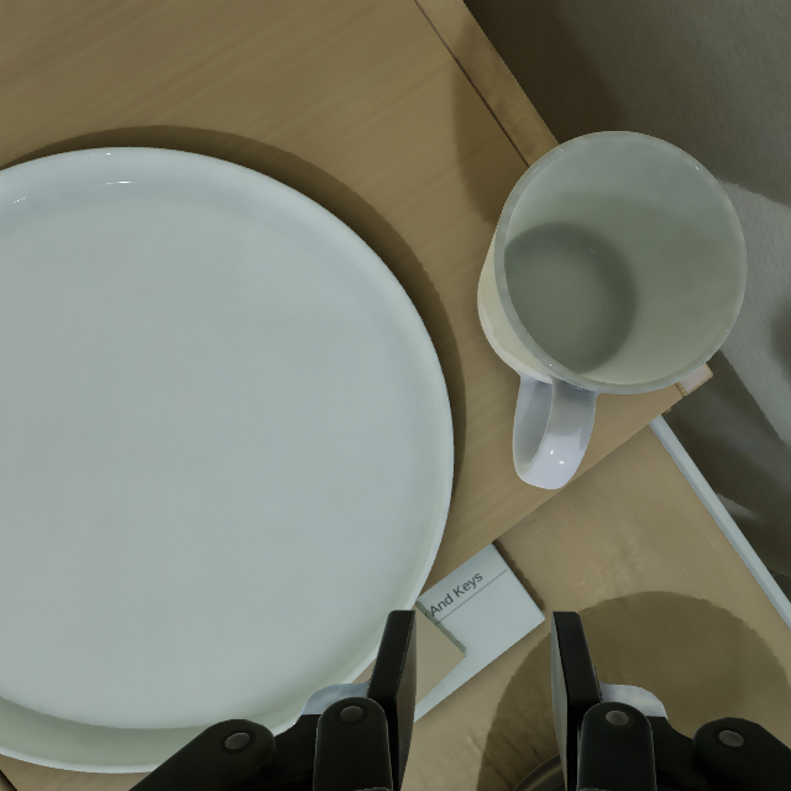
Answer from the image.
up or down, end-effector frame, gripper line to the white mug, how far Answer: up 9.6 cm
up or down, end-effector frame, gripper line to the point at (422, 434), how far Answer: up 2.1 cm
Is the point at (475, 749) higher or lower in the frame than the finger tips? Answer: lower
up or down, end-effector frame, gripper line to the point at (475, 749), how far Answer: down 15.8 cm
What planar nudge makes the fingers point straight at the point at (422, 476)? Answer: left 2.8 cm, up 0.1 cm
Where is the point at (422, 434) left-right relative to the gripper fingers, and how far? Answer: left 2.8 cm
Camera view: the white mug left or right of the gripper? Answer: right
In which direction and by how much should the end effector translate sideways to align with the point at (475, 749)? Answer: left 0.4 cm
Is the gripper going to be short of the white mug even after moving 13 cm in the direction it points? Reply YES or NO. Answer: YES
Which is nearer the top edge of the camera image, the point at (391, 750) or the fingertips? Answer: the fingertips
